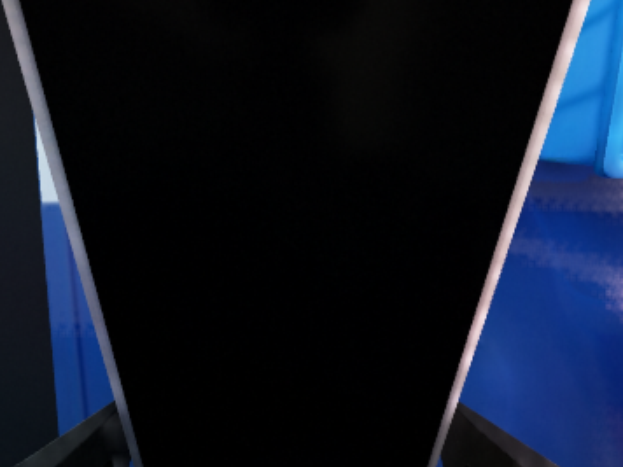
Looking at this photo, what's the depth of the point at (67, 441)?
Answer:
Roughly 75 millimetres.
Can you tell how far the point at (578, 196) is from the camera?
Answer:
The camera is 202 millimetres from the point at (578, 196).
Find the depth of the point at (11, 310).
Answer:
The point at (11, 310) sits about 928 millimetres away.
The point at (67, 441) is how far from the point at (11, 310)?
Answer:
1105 millimetres or so.
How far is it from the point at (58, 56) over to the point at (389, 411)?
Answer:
Best guess: 92 millimetres.
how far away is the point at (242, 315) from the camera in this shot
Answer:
78 millimetres, roughly.
